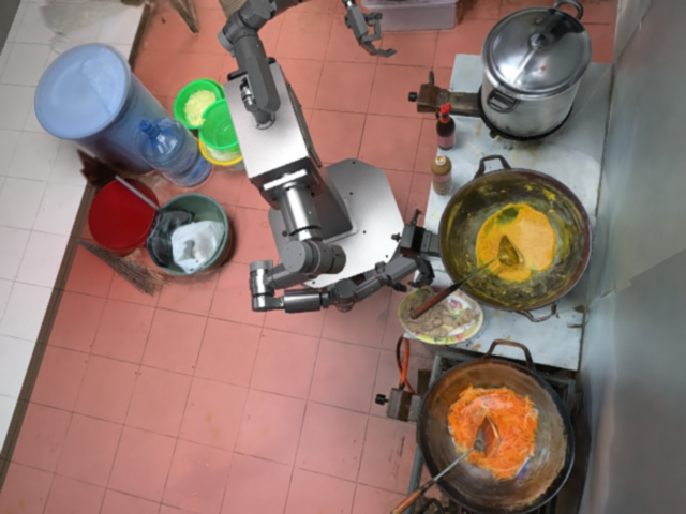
Query: What's the camera depth reading for the spot at (494, 393)? A rough figure will do. Answer in a sentence.
Result: It's 178 centimeters away.
Query: So how far away from us is the metal spatula near (483, 429) in this picture? A rough figure will do. Tell me briefly.
Result: 174 centimeters.
Query: Determine the distance from the spot at (644, 181) to the spot at (498, 58). A rough figure will do. Tell me briefly.
Result: About 59 centimeters apart.
Query: Estimate the distance between the camera and the pot lid near (517, 50). A rough figure will do. Tell me briefly.
Result: Roughly 177 centimeters.
Query: Range to the wok near (494, 375)? A rough figure will do. Tell me briefly.
Result: About 176 centimeters from the camera.
Query: So how far away from us is the spot at (142, 145) in this picture? A rough figure will do. Answer in a sentence.
Result: The camera is 270 centimeters from the spot at (142, 145).
Query: Looking at this photo, what's the depth of the spot at (498, 58)? A rough figure will do. Tell me briefly.
Result: Looks like 179 centimeters.
